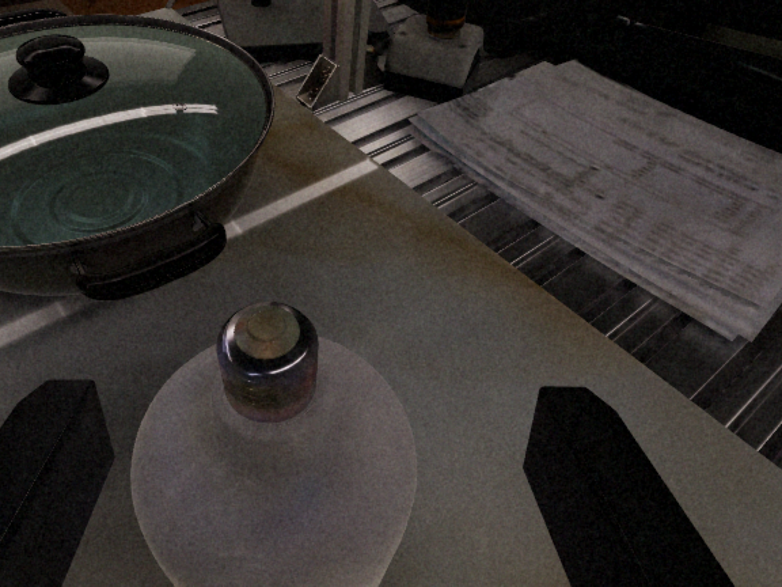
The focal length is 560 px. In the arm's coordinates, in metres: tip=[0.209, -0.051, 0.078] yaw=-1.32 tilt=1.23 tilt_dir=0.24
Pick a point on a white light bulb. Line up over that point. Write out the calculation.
White light bulb: pixel (306, 455)
Going straight down, the gripper lands at: (310, 577)
Error right in the image: about -0.002 m
Error up in the image: about 0.026 m
Image right, in the arm's axes = (cos(yaw), sin(yaw)) = (cos(-1.32), sin(-1.32)) = (0.248, -0.969)
Image up, in the arm's axes = (-sin(yaw), cos(yaw)) = (0.969, 0.248)
Move = error right * image right + error up * image up = -0.002 * (0.248, -0.969) + 0.026 * (0.969, 0.248) = (0.025, 0.008) m
New position = tip + move = (0.209, -0.051) + (0.025, 0.008) = (0.234, -0.043) m
Distance to move = sqrt(0.025^2 + 0.008^2) = 0.026 m
Lined up before the move (within 0.02 m)? 0.026 >= 0.02, so no
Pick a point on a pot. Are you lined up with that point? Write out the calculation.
Pot: pixel (208, 237)
Going straight down, the gripper lands at: (310, 577)
Error right in the image: about -0.054 m
Error up in the image: about 0.173 m
Image right, in the arm's axes = (cos(yaw), sin(yaw)) = (cos(-1.32), sin(-1.32)) = (0.248, -0.969)
Image up, in the arm's axes = (-sin(yaw), cos(yaw)) = (0.969, 0.248)
Move = error right * image right + error up * image up = -0.054 * (0.248, -0.969) + 0.173 * (0.969, 0.248) = (0.154, 0.095) m
New position = tip + move = (0.209, -0.051) + (0.154, 0.095) = (0.363, 0.044) m
Distance to move = sqrt(0.154^2 + 0.095^2) = 0.181 m
Lined up (within 0.02 m)? 0.181 >= 0.02, so no
